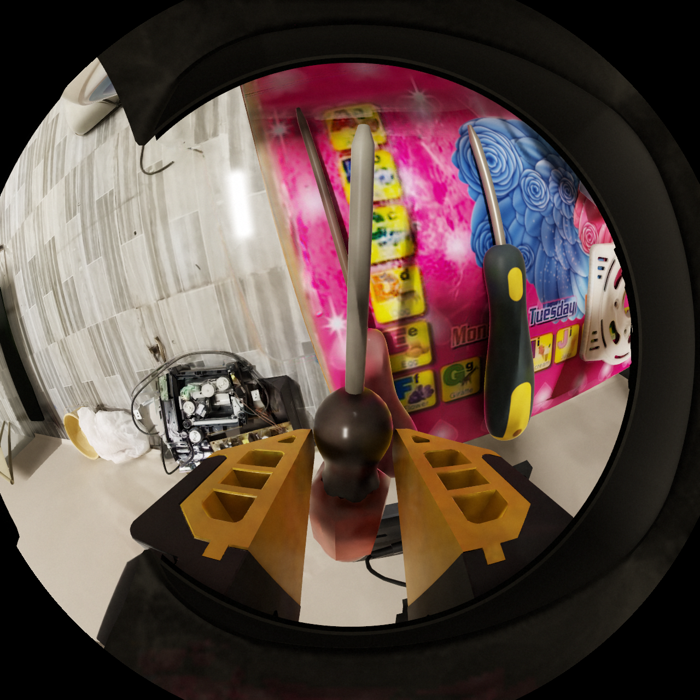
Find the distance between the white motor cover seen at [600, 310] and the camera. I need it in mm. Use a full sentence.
Measured from the camera, the white motor cover seen at [600, 310] is 142 mm away.

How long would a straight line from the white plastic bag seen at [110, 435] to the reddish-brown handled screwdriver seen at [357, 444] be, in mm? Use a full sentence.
Going straight from the white plastic bag seen at [110, 435] to the reddish-brown handled screwdriver seen at [357, 444] covers 701 mm.

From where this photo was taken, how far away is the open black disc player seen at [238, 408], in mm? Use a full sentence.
The open black disc player seen at [238, 408] has a depth from the camera of 452 mm.

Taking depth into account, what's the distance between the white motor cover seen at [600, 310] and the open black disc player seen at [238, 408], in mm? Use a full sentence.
Taking depth into account, the white motor cover seen at [600, 310] and the open black disc player seen at [238, 408] are 526 mm apart.

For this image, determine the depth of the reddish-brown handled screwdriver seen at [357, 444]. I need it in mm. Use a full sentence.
The range from the camera to the reddish-brown handled screwdriver seen at [357, 444] is 80 mm.

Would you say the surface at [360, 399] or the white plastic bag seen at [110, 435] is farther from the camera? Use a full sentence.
Of the surface at [360, 399] and the white plastic bag seen at [110, 435], the one sitting further away is the white plastic bag seen at [110, 435].

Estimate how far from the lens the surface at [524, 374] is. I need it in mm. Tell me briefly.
The surface at [524, 374] sits 133 mm from the camera.

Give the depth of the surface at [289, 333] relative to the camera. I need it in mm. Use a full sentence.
In this image, the depth of the surface at [289, 333] is roughly 460 mm.

